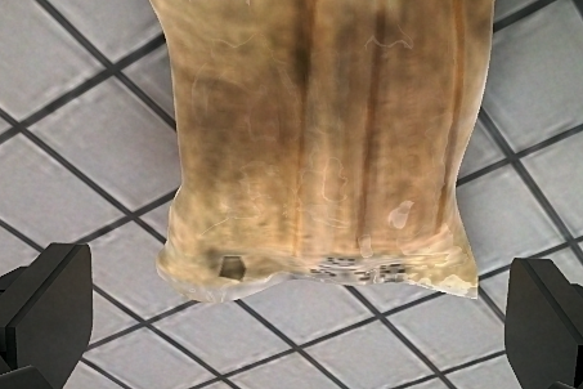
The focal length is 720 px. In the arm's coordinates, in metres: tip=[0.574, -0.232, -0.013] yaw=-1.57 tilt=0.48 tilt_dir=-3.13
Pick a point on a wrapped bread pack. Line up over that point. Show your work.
Wrapped bread pack: at (341, 146)
Spot straight below the gripper: (303, 176)
Gap right in the picture ~ 0.009 m
Gap up in the picture ~ 0.011 m
Picture right, in the arm's axes = (cos(yaw), sin(yaw)) = (cos(-1.57), sin(-1.57)) = (0.001, -1.000)
Picture up, in the arm's axes = (-sin(yaw), cos(yaw)) = (1.000, 0.001)
Move = gap right * picture right + gap up * picture up = 0.009 * (0.001, -1.000) + 0.011 * (1.000, 0.001) = (0.011, -0.009) m
Target = tip + move = (0.574, -0.232) + (0.011, -0.009) = (0.585, -0.241) m
Distance to move = sqrt(0.011**2 + (-0.009)**2) = 0.014 m
Lined up before moving (within 0.02 m)? 0.014 < 0.02, so yes
